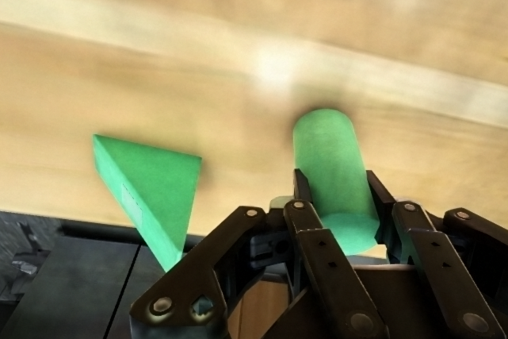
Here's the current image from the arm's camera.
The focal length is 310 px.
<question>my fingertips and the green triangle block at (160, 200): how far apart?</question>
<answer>3.9 in</answer>
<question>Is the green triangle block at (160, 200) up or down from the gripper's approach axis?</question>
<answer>down</answer>
